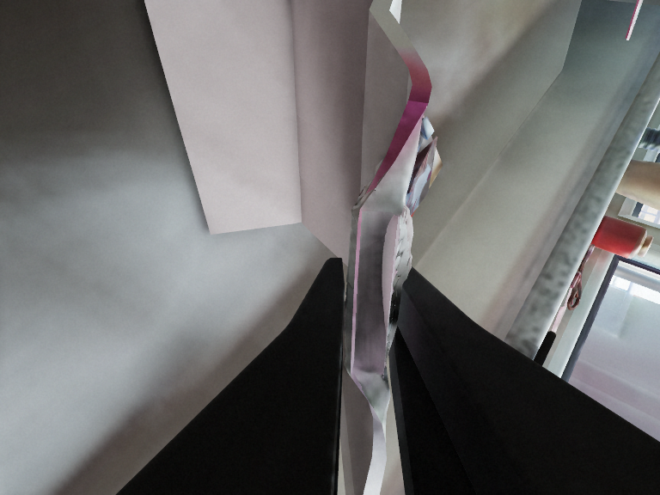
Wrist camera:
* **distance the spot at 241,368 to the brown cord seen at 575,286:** 488 mm
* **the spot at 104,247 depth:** 194 mm
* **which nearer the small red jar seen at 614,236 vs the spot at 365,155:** the spot at 365,155
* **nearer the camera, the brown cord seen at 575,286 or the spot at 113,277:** the spot at 113,277
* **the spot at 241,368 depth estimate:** 325 mm
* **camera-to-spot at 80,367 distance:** 209 mm
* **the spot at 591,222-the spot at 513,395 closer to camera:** the spot at 513,395
